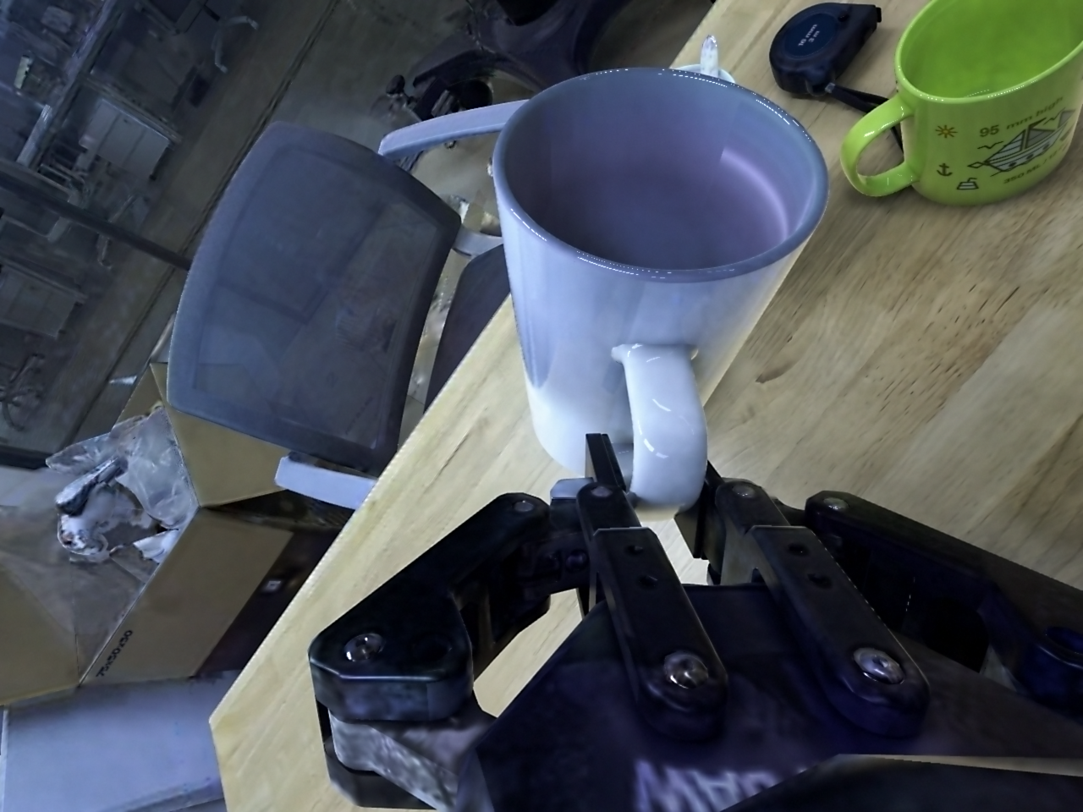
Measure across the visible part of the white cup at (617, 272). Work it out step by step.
Physical span ≈ 13.4 cm
Edges: (542, 444), (705, 74)
Apparent span = sqrt((705 - 542)^2 + (444 - 74)^2) = 404 px
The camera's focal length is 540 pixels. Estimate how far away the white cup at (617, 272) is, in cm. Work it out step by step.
Distance from the camera = focal length * physical span / apparent span = 540 * 13.4 / 404 = 17.9 cm
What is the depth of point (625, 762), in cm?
6.4
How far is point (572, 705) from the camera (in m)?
0.07
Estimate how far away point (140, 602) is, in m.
1.25
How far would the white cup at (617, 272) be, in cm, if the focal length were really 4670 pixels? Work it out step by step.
Distance from the camera = focal length * physical span / apparent span = 4670 * 13.4 / 404 = 154.9 cm
